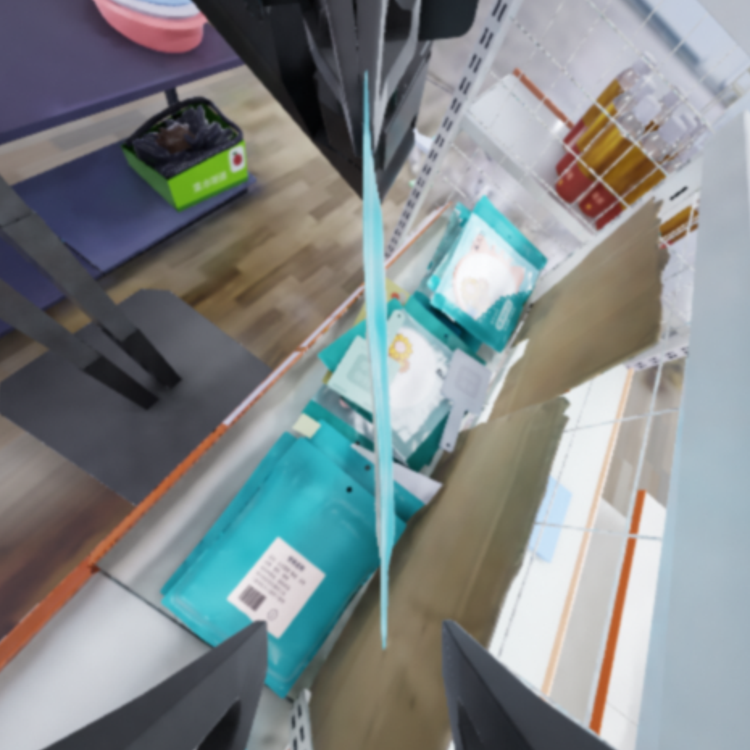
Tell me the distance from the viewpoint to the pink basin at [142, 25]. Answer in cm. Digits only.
89.7
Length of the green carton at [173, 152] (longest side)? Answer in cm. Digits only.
49.4
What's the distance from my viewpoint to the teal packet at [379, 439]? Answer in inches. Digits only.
3.7
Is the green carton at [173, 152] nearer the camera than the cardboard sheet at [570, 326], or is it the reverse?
cardboard sheet
